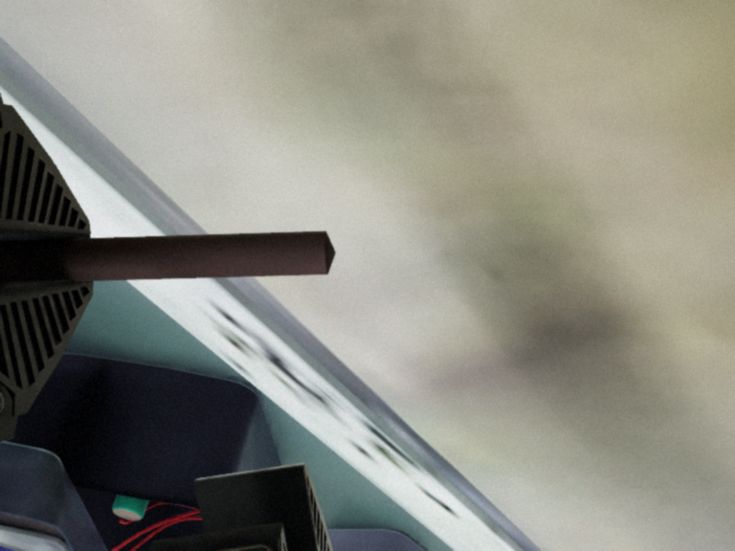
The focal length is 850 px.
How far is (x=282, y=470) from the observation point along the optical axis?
0.20 meters

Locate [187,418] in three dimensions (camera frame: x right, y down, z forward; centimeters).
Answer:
(-10.5, 8.3, 49.1)

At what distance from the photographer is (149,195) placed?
38.4 cm

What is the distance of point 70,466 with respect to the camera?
47.3cm

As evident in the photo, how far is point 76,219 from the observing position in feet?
0.65

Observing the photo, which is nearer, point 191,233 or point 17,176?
point 17,176

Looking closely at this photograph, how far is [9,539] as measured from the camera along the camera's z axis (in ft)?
1.64

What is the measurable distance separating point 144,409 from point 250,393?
6.2 centimetres

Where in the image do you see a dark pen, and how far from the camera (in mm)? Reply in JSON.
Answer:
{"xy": [136, 264], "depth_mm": 190}

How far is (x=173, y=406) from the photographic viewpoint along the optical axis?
1.629ft

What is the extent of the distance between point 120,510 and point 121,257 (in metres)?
0.33

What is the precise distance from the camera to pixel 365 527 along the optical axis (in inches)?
26.29

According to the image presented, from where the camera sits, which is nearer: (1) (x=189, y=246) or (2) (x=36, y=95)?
(1) (x=189, y=246)

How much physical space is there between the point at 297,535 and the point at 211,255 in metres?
0.07

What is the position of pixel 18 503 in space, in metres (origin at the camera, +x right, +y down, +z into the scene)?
(-0.167, 0.110, 0.407)

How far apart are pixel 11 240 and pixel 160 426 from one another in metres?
0.31

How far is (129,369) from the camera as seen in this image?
51.2 centimetres

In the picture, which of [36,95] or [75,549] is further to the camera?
[75,549]
